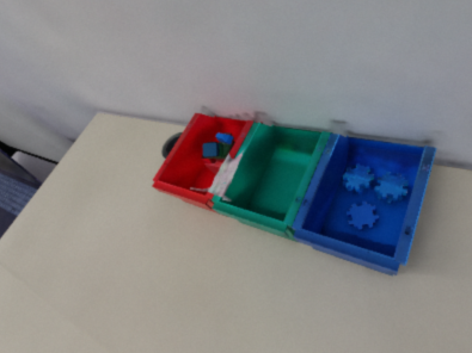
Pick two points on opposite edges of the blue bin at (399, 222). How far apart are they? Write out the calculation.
Real span ~ 12.3 cm
Opposite edges: (309, 184), (419, 213)
Span in the image = sqrt((419 - 309)**2 + (213 - 184)**2) = 114 px
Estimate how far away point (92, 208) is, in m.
0.574
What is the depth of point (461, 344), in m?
0.286
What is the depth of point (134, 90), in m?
0.555
